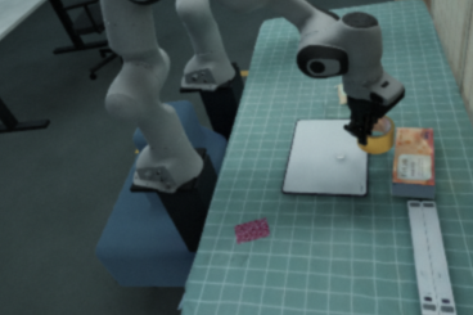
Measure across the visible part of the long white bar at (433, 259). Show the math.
True span ≈ 6.4 cm
Opposite edges: (415, 263), (445, 257)
Apparent span = sqrt((445 - 415)^2 + (263 - 257)^2) = 31 px
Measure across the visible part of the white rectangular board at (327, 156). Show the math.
True span ≈ 22.3 cm
Opposite edges: (289, 155), (368, 158)
Apparent span = sqrt((368 - 289)^2 + (158 - 155)^2) = 79 px
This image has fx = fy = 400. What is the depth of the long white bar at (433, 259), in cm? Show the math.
Distance from the camera = focal length * true span / apparent span = 400 * 6.4 / 31 = 82.6 cm
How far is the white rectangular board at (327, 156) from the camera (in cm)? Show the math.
Distance from the camera = focal length * true span / apparent span = 400 * 22.3 / 79 = 112.9 cm
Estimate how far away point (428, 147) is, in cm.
104.1
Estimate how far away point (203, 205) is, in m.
1.235
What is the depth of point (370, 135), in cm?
100.6
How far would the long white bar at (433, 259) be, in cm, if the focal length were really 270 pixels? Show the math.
Distance from the camera = focal length * true span / apparent span = 270 * 6.4 / 31 = 55.7 cm
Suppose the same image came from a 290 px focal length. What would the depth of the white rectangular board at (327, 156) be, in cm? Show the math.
Distance from the camera = focal length * true span / apparent span = 290 * 22.3 / 79 = 81.9 cm
